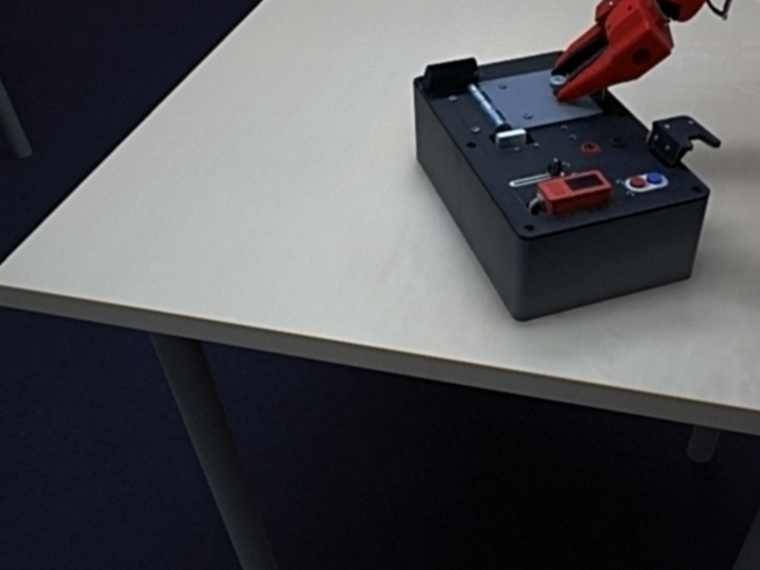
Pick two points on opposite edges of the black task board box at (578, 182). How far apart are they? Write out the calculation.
Actual size ~ 21.8 cm
Edge pixels: (438, 193), (694, 174)
Apparent size = sqrt((694 - 438)**2 + (193 - 174)**2) = 257 px
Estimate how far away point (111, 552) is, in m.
1.32
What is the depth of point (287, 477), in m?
1.42
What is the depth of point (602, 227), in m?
0.58
